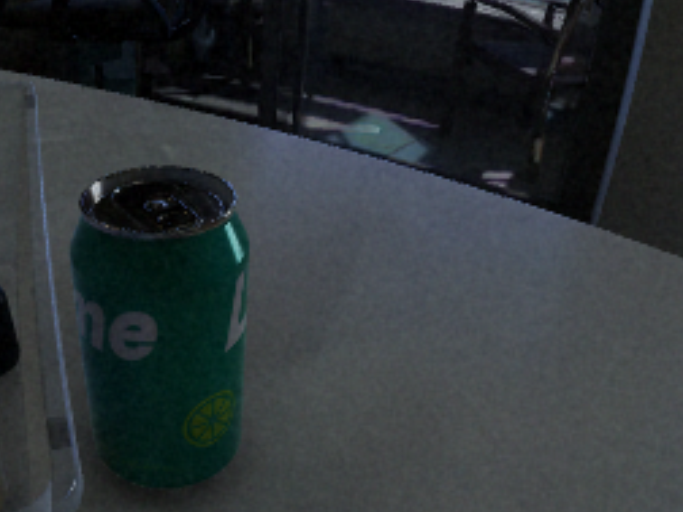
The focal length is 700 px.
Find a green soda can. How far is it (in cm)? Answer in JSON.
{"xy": [196, 280], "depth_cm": 22.2}
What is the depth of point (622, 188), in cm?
143.4
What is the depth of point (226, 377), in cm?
25.4
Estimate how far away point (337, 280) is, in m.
0.427
